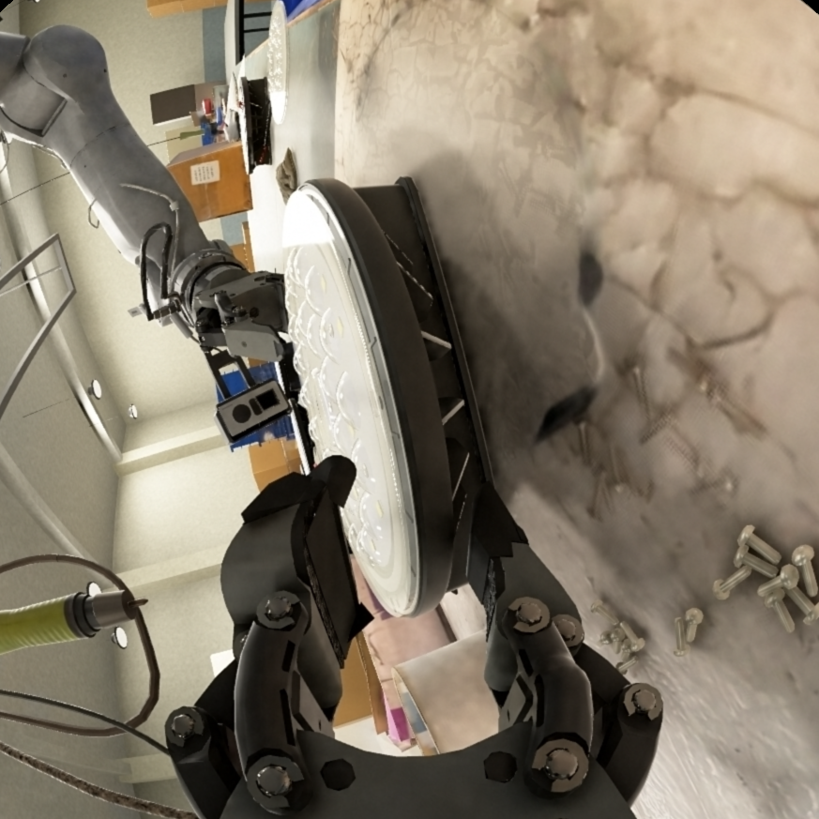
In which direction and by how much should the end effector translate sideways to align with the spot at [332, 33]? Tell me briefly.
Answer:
That's 50 mm to the left.
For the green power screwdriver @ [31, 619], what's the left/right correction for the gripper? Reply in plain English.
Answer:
284 mm to the left to line up with the green power screwdriver @ [31, 619].
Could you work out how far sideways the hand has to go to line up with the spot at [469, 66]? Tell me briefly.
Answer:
Just about 19 mm to the right.
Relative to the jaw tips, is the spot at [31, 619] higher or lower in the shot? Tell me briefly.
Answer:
The spot at [31, 619] is lower in the shot.
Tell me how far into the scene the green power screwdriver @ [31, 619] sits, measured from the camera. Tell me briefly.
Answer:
The camera is 202 mm from the green power screwdriver @ [31, 619].
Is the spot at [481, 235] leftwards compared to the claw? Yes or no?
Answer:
no
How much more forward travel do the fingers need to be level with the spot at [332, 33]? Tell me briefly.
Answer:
I'd say 240 mm.
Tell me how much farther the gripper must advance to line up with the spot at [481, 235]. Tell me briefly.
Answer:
Something like 42 mm.
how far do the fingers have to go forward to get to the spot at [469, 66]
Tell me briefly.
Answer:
Approximately 46 mm.
